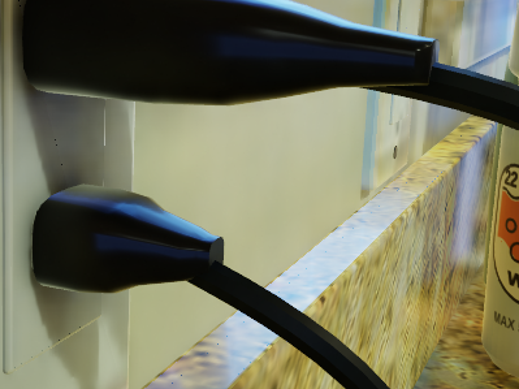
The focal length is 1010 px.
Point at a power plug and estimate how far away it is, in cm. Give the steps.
Position in the image: (65, 53)
Opposite edges: (22, 34), (438, 57)
Apparent size = sqrt((438 - 22)^2 + (57 - 34)^2) = 417 px
Physical size: about 6.4 cm
Distance = focal length * physical size / apparent size = 1010 * 6.4 / 417 = 15.5 cm
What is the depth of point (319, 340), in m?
0.16
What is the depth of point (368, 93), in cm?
42.1
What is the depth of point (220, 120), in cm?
26.9
